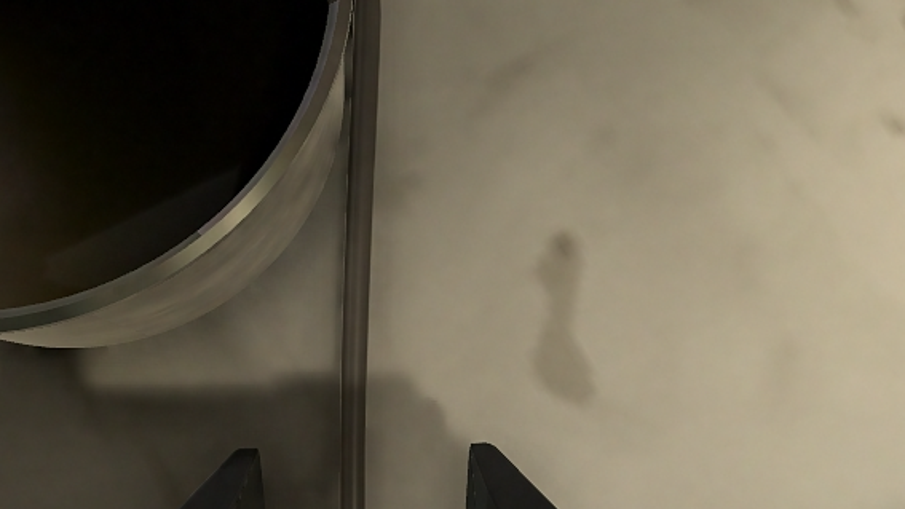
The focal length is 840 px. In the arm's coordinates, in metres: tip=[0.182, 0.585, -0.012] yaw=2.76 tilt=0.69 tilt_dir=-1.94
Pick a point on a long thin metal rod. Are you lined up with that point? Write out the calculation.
Long thin metal rod: at (371, 5)
Going straight down, the gripper lands at: (366, 477)
Error right in the image ≈ 0.002 m
Error up in the image ≈ 0.073 m
Image right, in the arm's axes = (cos(yaw), sin(yaw)) = (cos(2.76), sin(2.76)) = (-0.928, 0.372)
Image up, in the arm's axes = (-sin(yaw), cos(yaw)) = (-0.372, -0.928)
Move = error right × image right + error up × image up = 0.002 × (-0.928, 0.372) + 0.073 × (-0.372, -0.928) = (-0.029, -0.067) m
Goal = tip + move = (0.182, 0.585) + (-0.029, -0.067) = (0.153, 0.518) m
Distance to move = √((-0.029)² + (-0.067)²) = 0.073 m
Lined up (within 0.02 m)? 0.073 ≥ 0.02, so no
